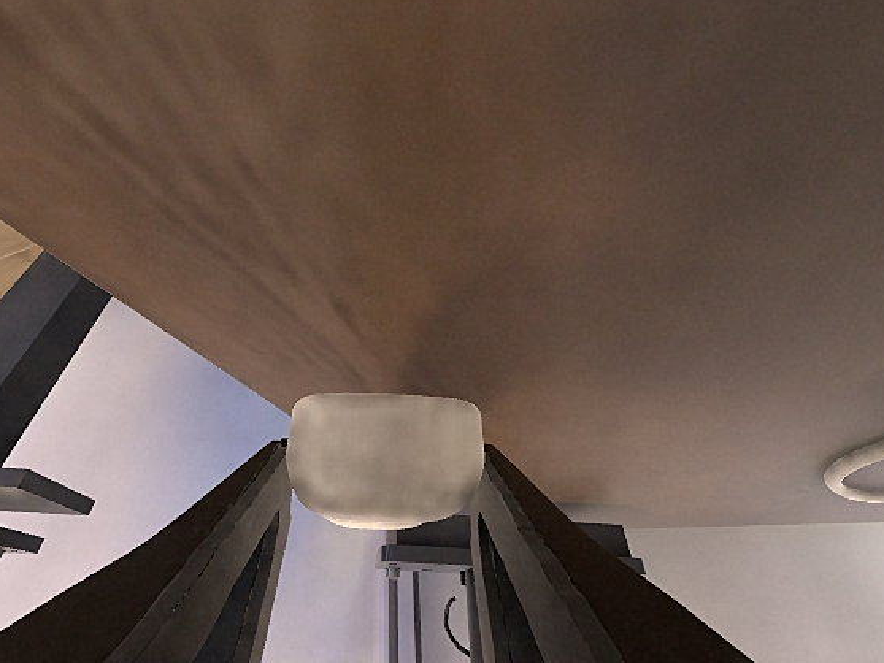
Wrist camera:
<question>What left-right shift would put the TCP in line with the white cord?</question>
<answer>Right by 9.8 inches</answer>
<question>Checking: how far is the white cord from my camera right now?</question>
<answer>8.2 inches</answer>
